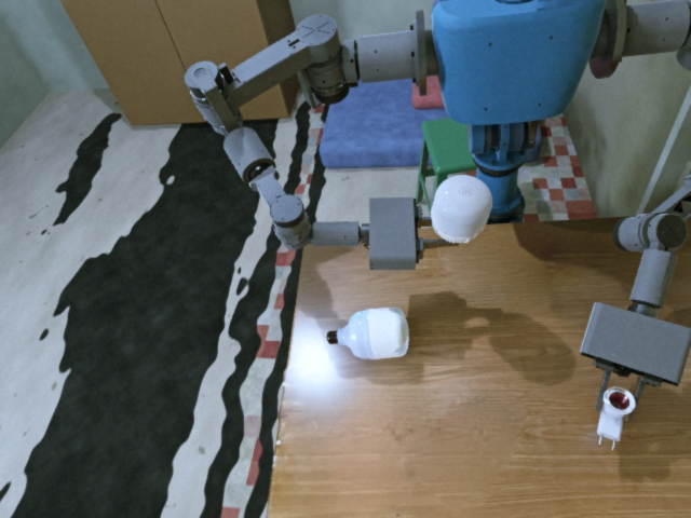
Which is the more distant of the spot at (97, 371) and the large white led bulb located at (450, 204)?
Answer:
the spot at (97, 371)
am i right that the socket located at (612, 409) is further from camera than the spot at (565, 9)
Answer:
no
Between the socket located at (612, 409) and the spot at (598, 167), how far is it in meters?
Answer:
1.58 m
Distance, the spot at (53, 372) to the large white led bulb located at (450, 204) in meters?
Answer:
1.89 m
what is distance of the spot at (598, 167) to the camera
In meters, please.
Answer:
2.06 m
